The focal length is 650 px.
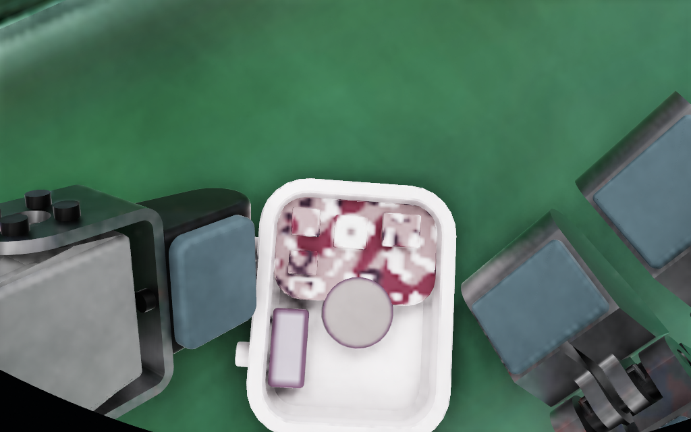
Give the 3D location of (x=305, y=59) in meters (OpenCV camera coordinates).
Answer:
(-0.009, -0.037, 0.152)

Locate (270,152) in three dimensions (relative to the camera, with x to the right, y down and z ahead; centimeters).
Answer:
(-1.7, -1.5, 14.9)

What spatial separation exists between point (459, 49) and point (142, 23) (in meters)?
0.07

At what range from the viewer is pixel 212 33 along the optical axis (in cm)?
15.2

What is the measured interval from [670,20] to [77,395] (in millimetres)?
156

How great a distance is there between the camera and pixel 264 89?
0.15m

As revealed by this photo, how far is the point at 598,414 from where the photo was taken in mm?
117

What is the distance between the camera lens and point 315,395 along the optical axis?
13.5cm

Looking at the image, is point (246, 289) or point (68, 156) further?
point (68, 156)

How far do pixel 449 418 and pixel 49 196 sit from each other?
0.307ft

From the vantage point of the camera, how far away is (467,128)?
0.15 meters

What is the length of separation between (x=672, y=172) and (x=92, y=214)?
0.317 ft

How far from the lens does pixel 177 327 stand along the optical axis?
11.4 centimetres

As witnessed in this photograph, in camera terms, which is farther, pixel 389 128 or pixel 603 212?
pixel 389 128

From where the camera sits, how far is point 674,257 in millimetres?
111

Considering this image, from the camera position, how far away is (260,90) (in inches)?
5.93

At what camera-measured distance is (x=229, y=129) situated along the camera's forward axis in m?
0.15

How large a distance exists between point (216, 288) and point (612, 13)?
118 millimetres

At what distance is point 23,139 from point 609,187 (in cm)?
12.4

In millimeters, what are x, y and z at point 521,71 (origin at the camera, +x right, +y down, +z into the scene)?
(43, -35, 156)
